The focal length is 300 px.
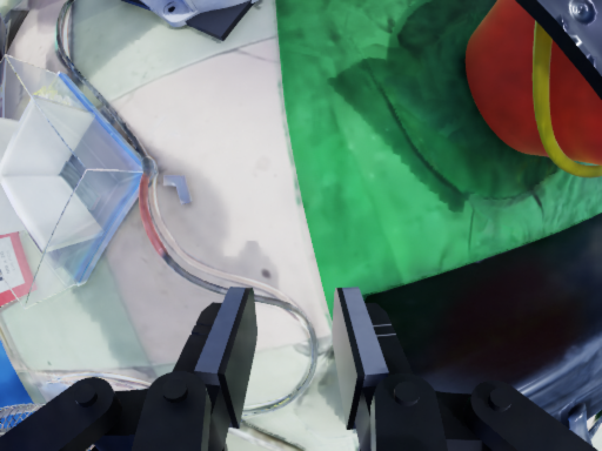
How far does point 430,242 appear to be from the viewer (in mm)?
263

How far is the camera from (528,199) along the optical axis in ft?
0.84

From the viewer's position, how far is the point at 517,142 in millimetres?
223

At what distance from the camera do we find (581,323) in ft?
0.55

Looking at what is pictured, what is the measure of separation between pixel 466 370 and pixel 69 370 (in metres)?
0.48

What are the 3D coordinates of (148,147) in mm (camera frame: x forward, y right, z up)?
(257, -149, 76)

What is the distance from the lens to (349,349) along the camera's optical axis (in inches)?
2.44

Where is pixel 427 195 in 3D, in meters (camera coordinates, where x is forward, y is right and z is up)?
(0.257, 0.117, 0.028)

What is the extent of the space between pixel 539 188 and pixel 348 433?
1.206 feet

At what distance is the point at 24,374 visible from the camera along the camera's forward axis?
0.30 m

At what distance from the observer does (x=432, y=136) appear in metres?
0.25

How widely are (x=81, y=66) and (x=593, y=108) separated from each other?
46.3cm

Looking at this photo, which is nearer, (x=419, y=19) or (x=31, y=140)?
(x=31, y=140)

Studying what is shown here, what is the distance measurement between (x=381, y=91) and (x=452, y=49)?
0.320 feet

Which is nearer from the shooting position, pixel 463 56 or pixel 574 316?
pixel 574 316

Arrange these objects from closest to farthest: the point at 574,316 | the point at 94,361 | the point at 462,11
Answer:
1. the point at 574,316
2. the point at 462,11
3. the point at 94,361

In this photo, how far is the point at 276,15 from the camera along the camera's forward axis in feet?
0.78

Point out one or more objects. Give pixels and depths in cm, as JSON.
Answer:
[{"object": "electric cable", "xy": [155, 237], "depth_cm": 20.4}, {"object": "small blue l-shaped block", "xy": [169, 180], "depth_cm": 25.6}]
